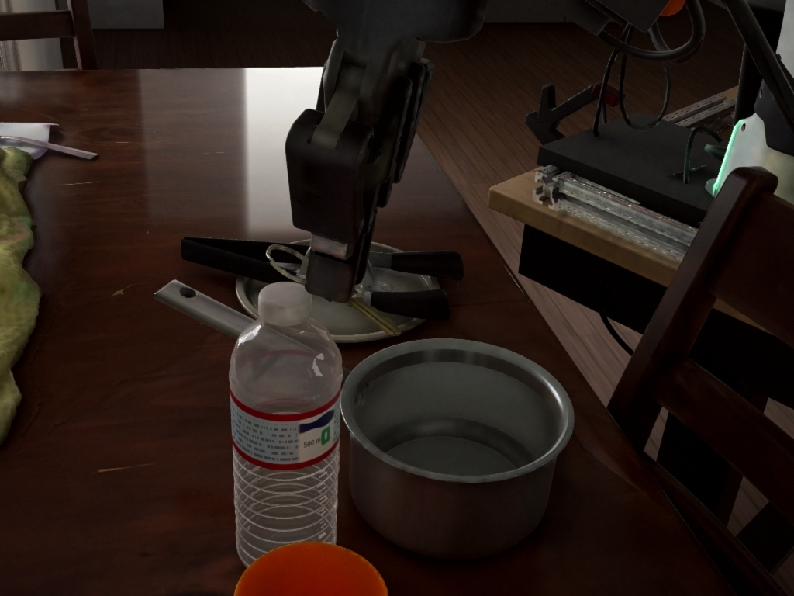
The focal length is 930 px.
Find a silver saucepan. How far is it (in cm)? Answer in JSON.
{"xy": [477, 415], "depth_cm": 70.5}
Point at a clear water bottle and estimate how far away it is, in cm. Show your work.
Location: (288, 431)
Opposite edges: (232, 443), (339, 443)
Span in pixels = 339 - 232 = 107 px
True span ≈ 6.1 cm
Depth = focal length * true span / span in pixels = 930 * 6.1 / 107 = 53.0 cm
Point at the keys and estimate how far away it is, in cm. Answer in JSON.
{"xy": [375, 315], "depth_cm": 43.3}
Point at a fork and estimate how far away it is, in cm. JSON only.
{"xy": [70, 150], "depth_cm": 113.2}
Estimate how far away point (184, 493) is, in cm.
64.2
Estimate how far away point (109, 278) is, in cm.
88.6
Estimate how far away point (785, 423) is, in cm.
201.7
